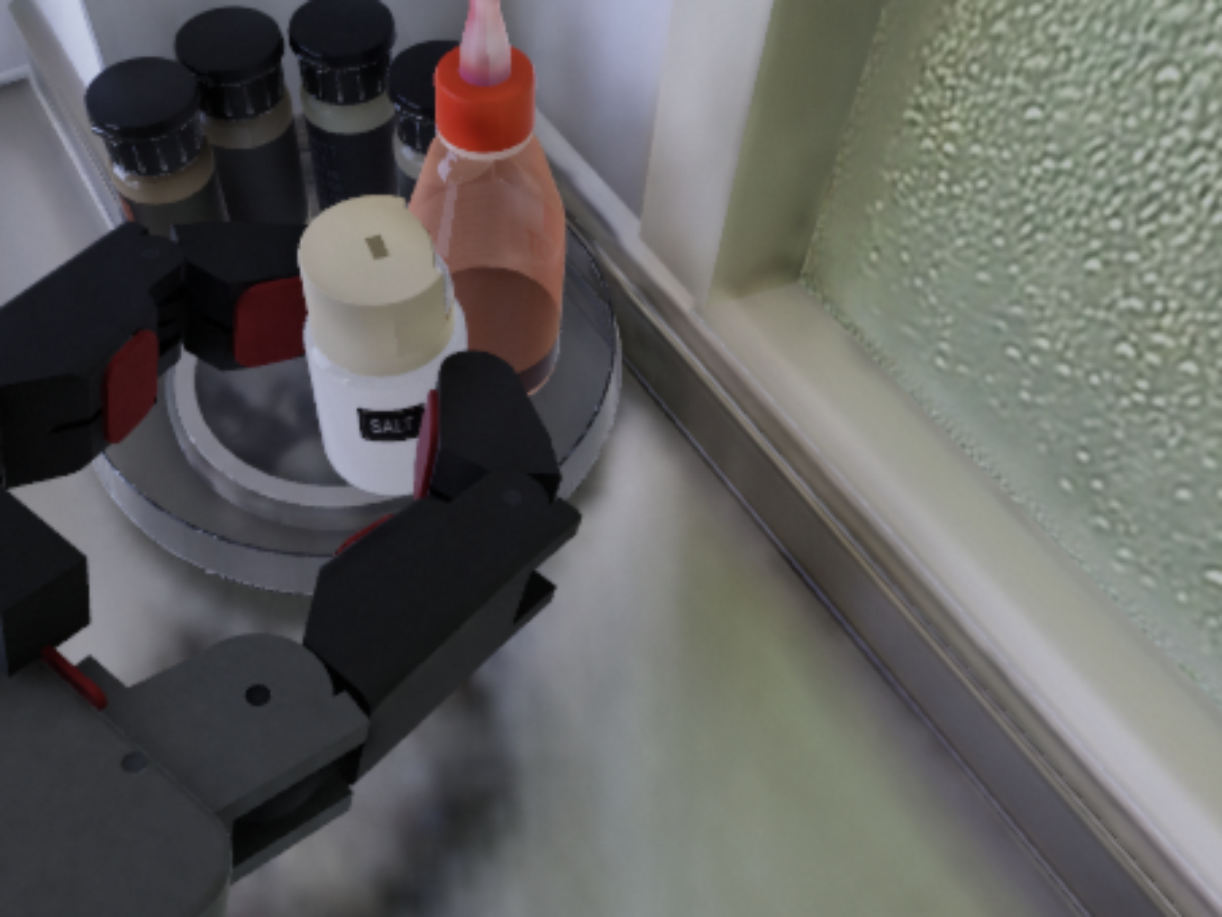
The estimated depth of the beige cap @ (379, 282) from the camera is 13.8 inches.
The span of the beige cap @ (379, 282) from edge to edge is 1.6 inches.
